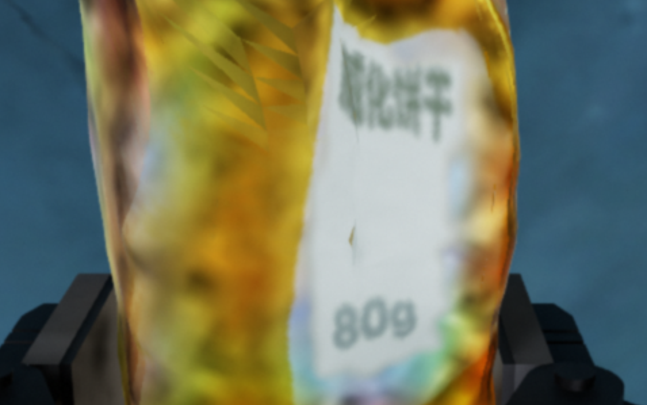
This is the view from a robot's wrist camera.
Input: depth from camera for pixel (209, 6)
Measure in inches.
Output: The depth is 5.9 in.
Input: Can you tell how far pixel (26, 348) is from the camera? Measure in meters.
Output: It's about 0.174 m away.
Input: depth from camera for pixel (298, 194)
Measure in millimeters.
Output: Roughly 152 mm.
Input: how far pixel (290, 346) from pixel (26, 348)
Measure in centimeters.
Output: About 4.2 cm.
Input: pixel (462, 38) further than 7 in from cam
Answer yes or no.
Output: no
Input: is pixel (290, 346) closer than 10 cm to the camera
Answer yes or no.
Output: no
